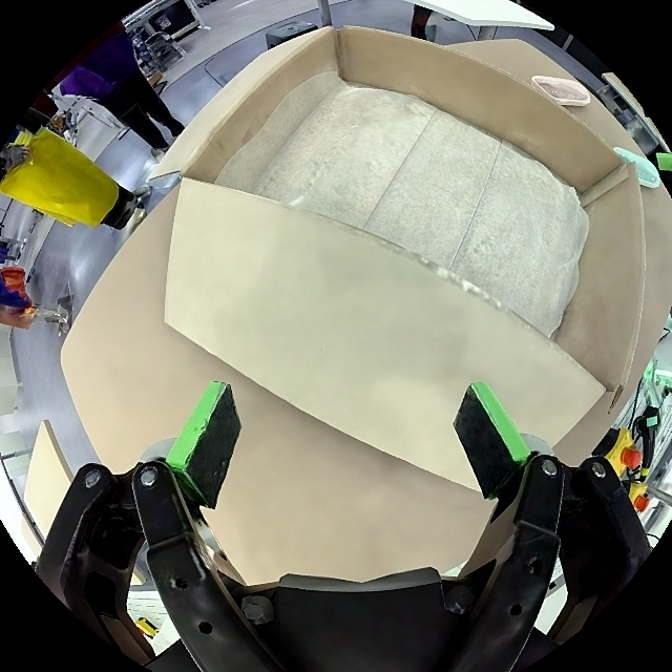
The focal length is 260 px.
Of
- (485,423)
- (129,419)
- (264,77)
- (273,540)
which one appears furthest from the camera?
(129,419)

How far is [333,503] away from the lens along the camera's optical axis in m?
0.226

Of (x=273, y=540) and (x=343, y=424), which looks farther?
(x=273, y=540)

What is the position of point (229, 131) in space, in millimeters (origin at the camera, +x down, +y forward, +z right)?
(-170, 161, -89)

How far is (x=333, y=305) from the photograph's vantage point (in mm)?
152

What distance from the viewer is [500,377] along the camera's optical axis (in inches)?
5.33

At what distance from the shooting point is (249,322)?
17.8cm

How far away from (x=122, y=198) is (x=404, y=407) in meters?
1.982

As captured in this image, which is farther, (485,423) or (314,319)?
(314,319)

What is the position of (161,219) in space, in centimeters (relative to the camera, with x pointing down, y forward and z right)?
(-14.7, 26.0, -22.2)

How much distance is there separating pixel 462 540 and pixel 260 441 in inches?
9.86

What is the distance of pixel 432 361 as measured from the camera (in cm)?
14.6

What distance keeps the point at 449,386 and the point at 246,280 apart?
0.147 metres

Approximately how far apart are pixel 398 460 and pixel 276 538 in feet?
0.553

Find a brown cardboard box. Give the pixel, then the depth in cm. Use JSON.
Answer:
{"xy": [415, 350], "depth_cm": 14.6}

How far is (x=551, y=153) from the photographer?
0.179 meters

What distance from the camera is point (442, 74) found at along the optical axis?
0.547 feet

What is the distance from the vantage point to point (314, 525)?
0.228m
